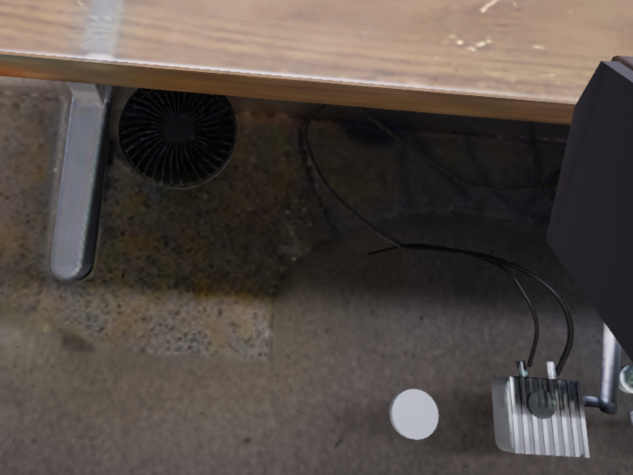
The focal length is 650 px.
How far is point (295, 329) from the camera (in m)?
1.117
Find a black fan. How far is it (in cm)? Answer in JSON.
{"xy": [175, 120], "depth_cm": 113.6}
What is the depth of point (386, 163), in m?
1.233
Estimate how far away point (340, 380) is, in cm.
109.3
